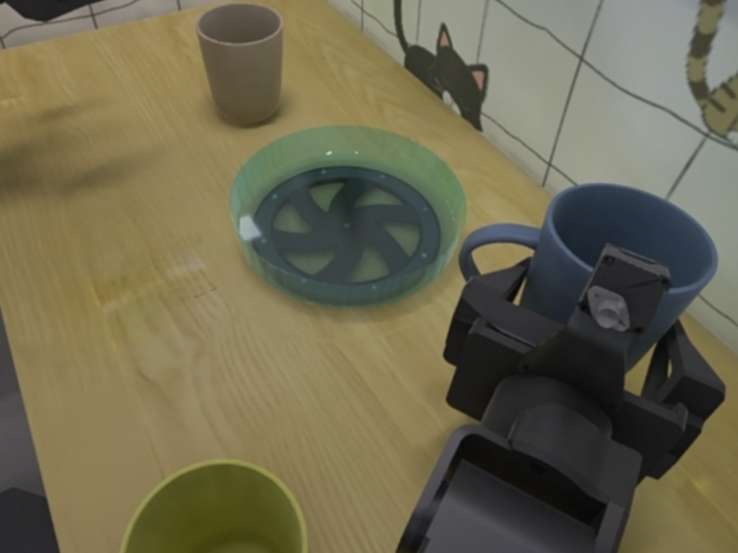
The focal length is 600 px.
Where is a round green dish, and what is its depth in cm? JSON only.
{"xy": [378, 204], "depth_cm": 56.8}
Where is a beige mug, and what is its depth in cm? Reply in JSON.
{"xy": [245, 58], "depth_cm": 59.5}
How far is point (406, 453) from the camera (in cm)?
42.4
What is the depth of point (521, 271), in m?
0.345
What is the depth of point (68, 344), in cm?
47.7
